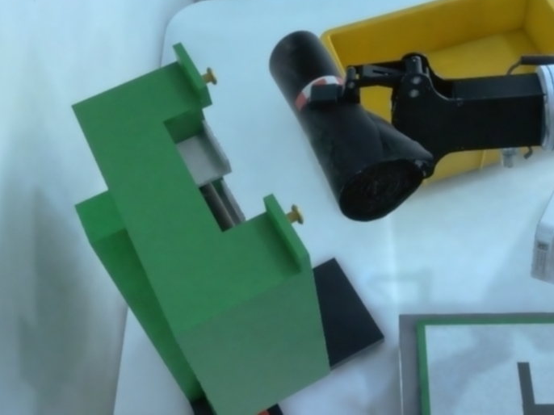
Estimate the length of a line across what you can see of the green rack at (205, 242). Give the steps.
True span ≈ 23.1 cm
Opposite edges: (109, 89), (299, 390)
Span in the image = √((299 - 109)² + (390 - 89)²) = 356 px
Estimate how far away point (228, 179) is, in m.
0.78
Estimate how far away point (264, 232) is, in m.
0.42
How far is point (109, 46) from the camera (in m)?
0.72
